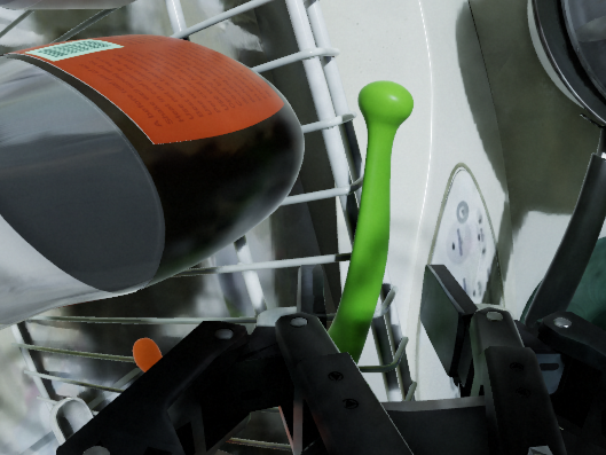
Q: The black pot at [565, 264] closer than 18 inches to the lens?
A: yes
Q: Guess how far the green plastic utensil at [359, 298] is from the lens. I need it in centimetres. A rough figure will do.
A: It's about 17 centimetres away.
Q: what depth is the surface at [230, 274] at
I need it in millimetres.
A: I'd say 638 millimetres.
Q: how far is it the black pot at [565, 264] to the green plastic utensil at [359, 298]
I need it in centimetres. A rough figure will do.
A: The distance is about 22 centimetres.
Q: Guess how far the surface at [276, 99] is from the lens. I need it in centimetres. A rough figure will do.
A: Its depth is about 15 centimetres.
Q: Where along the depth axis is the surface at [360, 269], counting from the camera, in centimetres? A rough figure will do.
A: About 17 centimetres.
